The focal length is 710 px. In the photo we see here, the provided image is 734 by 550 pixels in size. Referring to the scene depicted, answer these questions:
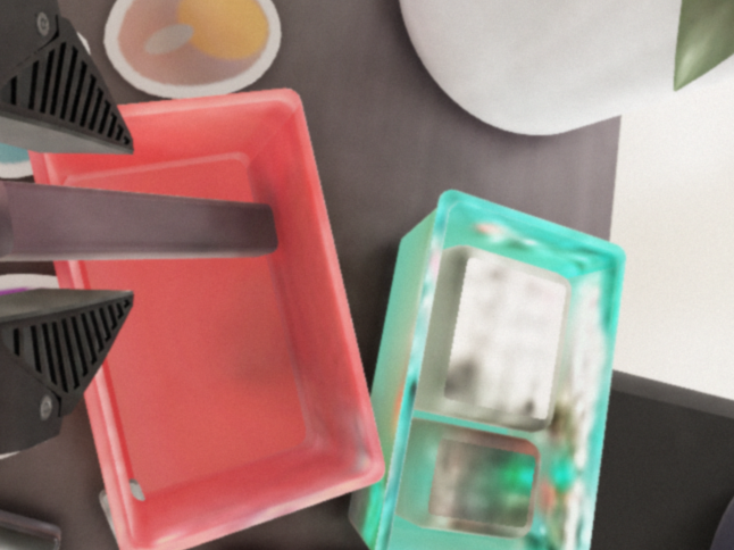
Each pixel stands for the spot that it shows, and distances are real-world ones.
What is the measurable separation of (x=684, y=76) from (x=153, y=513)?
0.725 ft

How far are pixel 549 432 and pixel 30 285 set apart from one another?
0.22m

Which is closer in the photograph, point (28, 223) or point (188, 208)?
point (28, 223)

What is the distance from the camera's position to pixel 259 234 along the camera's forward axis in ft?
0.92

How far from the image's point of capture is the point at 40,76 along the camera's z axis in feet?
0.49

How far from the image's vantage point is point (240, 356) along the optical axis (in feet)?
0.96

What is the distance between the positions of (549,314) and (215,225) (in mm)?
144

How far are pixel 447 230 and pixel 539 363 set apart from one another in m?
0.07

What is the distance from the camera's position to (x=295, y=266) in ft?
0.92

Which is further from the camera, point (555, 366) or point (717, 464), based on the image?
point (717, 464)

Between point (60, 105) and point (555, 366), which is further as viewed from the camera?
point (555, 366)

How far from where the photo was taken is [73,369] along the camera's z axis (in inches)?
6.68

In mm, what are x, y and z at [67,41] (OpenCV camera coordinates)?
(-67, -53, 162)

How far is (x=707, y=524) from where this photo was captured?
27.55 inches

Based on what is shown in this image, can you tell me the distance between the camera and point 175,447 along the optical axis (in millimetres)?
280

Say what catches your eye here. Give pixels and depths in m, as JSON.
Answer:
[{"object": "dark rectangular bar", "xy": [49, 209], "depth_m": 0.202}, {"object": "picture card", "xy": [200, 40], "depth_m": 0.302}]

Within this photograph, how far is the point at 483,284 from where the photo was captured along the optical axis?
293 millimetres

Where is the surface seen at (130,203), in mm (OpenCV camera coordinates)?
(-75, -23, 228)
